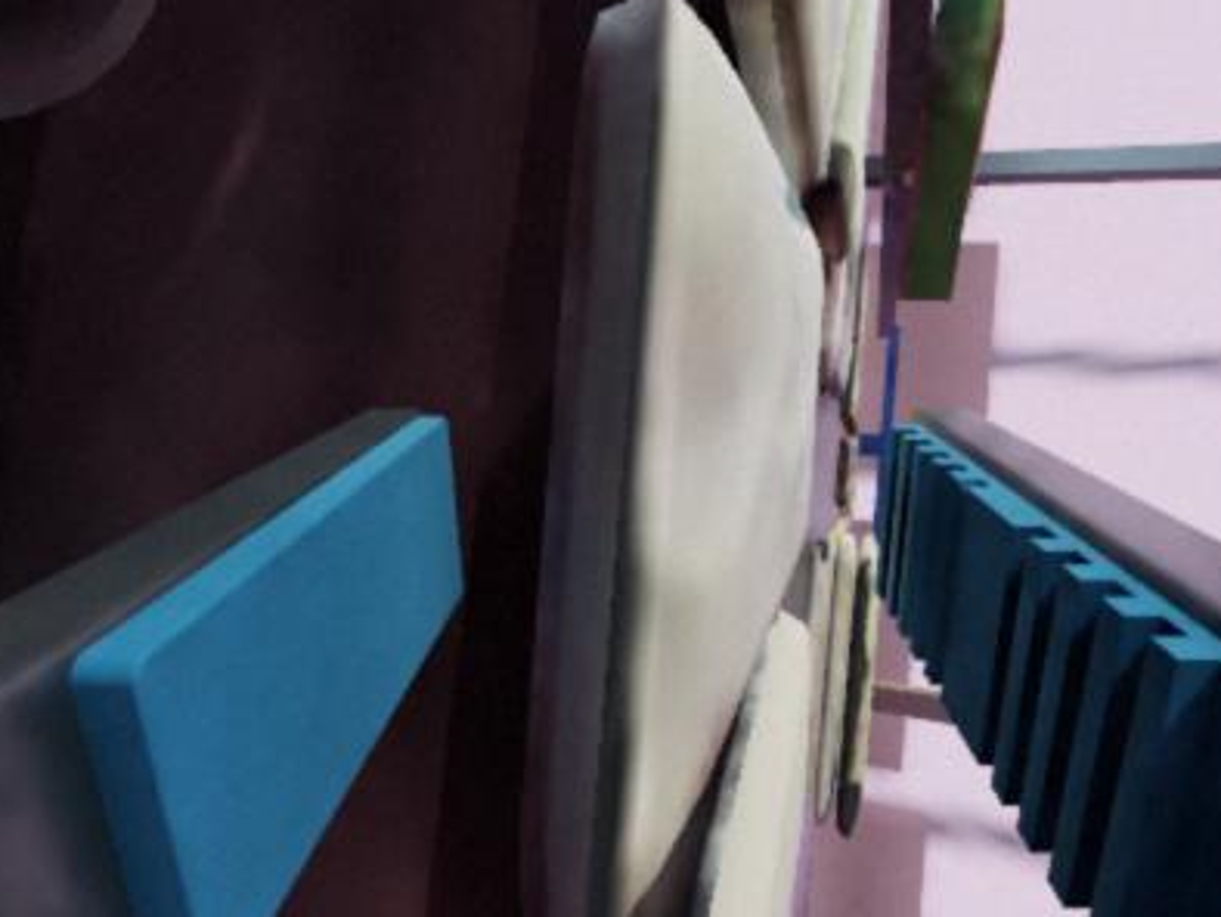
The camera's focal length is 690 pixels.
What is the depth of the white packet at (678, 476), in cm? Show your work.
True span: about 9.1 cm
Endpoints: (645, 898), (714, 37)
Span in the image = sqrt((714 - 645)^2 + (898 - 37)^2) = 864 px
Depth = focal length * true span / span in the image = 690 * 9.1 / 864 = 7.3 cm
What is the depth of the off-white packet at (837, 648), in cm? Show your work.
True span: about 17.9 cm
Endpoints: (822, 823), (847, 533)
Span in the image = sqrt((847 - 822)^2 + (823 - 533)^2) = 291 px
Depth = focal length * true span / span in the image = 690 * 17.9 / 291 = 42.4 cm
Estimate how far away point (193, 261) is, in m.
0.167
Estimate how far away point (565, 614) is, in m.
0.070
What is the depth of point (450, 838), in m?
0.115
